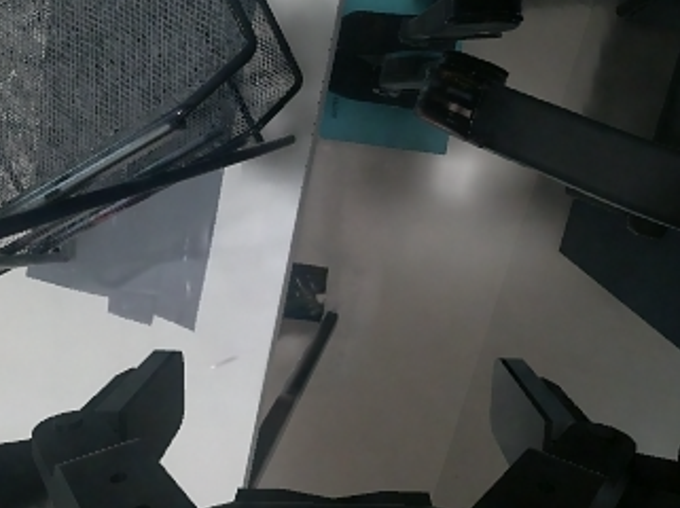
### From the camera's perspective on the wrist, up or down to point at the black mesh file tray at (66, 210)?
up

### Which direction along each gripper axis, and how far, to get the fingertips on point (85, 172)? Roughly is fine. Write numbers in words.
thirteen centimetres to the left, five centimetres up, thirteen centimetres forward

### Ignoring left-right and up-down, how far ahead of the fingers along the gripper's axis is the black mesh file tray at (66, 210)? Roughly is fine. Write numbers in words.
thirteen centimetres

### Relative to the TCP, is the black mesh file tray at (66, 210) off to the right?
no

